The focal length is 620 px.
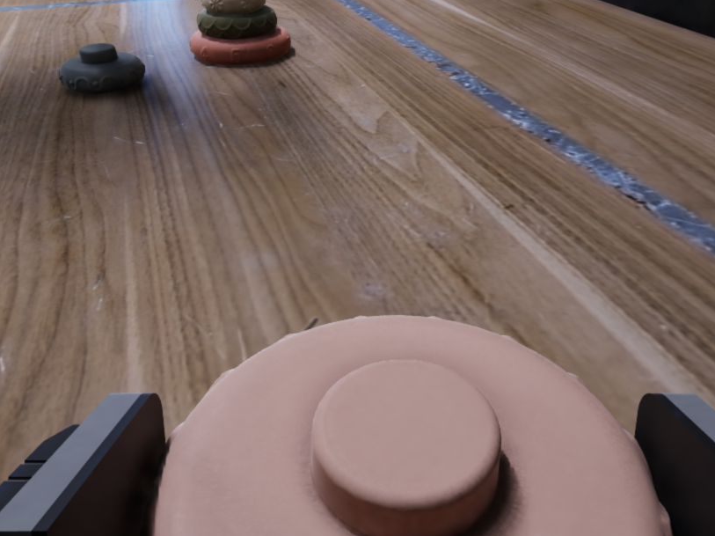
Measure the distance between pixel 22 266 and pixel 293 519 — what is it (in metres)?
0.244

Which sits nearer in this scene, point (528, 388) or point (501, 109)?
point (528, 388)

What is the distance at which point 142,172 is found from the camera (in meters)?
0.357

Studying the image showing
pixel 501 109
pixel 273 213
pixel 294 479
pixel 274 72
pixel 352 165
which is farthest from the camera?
pixel 274 72

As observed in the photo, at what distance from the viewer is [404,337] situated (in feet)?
0.362

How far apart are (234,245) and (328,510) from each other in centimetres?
21.8

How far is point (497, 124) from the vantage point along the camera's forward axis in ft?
1.341

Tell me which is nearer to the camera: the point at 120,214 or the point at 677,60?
the point at 120,214

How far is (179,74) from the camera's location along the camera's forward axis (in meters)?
0.507

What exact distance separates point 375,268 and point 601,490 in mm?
192

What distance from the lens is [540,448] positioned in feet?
0.295

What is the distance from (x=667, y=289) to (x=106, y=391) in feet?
0.724

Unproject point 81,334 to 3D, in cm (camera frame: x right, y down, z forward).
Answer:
(-10.5, 2.5, 23.8)

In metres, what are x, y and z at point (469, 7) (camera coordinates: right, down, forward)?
(0.122, -0.284, 0.693)

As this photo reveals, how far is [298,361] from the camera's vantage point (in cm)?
10.6

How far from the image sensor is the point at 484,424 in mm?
83

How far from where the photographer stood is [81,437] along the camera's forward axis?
8.2cm
